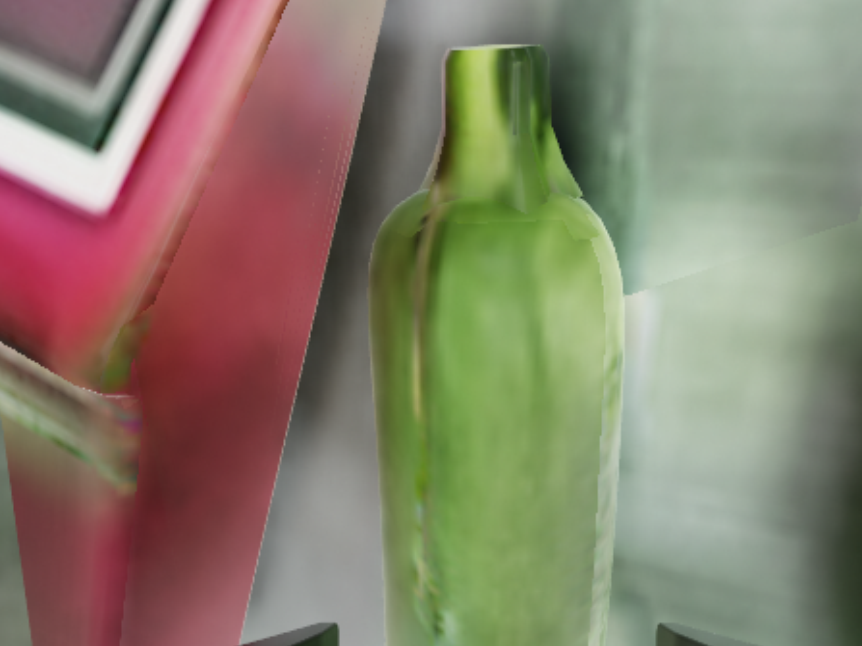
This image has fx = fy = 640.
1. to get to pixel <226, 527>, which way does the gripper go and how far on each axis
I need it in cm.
left 6.2 centimetres, up 2.2 centimetres, forward 0.7 centimetres
